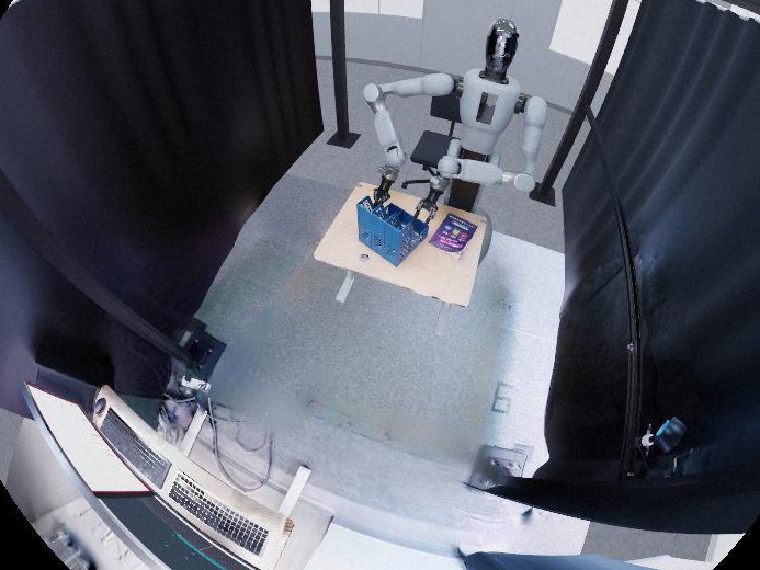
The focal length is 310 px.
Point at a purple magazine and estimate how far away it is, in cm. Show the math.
Position in the image: (447, 238)
Opposite edges: (438, 227), (468, 243)
Apparent size = √((468 - 438)² + (243 - 227)²) = 34 px
Physical size ≈ 18.3 cm
Depth = focal length · physical size / apparent size = 310 · 18.3 / 34 = 166.9 cm
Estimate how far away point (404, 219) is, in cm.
167.4
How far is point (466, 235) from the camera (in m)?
1.64
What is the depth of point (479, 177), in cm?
131.0
